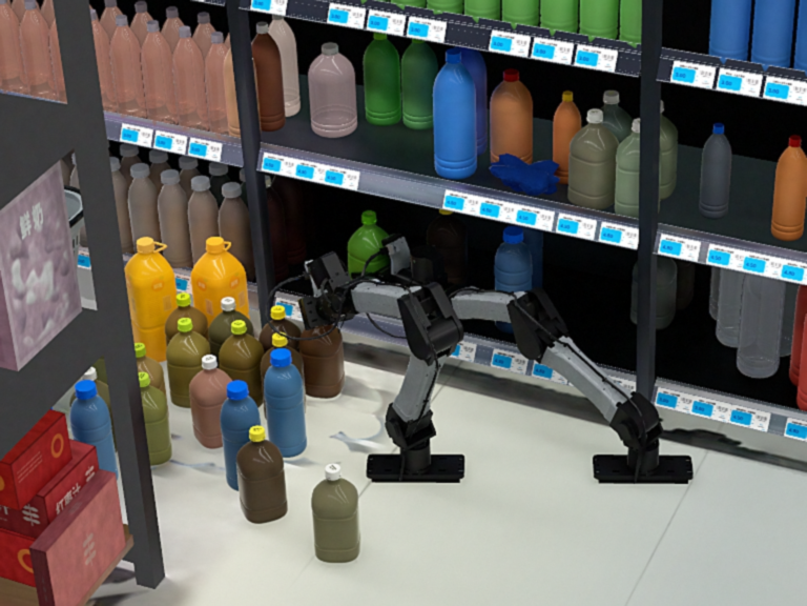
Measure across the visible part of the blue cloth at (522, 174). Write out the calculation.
Physical size ≈ 14.4 cm
Edge pixels: (489, 170), (560, 180)
Size in the image = √((560 - 489)² + (180 - 170)²) = 72 px
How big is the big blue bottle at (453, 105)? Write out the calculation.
Physical size ≈ 24.7 cm
Edge pixels: (453, 64), (455, 179)
Size in the image = √((455 - 453)² + (179 - 64)²) = 115 px
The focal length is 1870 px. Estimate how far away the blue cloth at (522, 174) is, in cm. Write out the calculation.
Distance = focal length × physical size / size in the image = 1870 × 14.4 / 72 = 374.0 cm
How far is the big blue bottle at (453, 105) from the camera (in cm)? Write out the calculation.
Distance = focal length × physical size / size in the image = 1870 × 24.7 / 115 = 401.6 cm
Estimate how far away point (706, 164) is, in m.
3.642
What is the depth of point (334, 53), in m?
3.976
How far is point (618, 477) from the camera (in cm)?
376.2
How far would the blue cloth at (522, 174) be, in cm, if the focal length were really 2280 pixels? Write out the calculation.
Distance = focal length × physical size / size in the image = 2280 × 14.4 / 72 = 456.0 cm
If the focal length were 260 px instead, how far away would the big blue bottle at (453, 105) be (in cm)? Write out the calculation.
Distance = focal length × physical size / size in the image = 260 × 24.7 / 115 = 55.8 cm
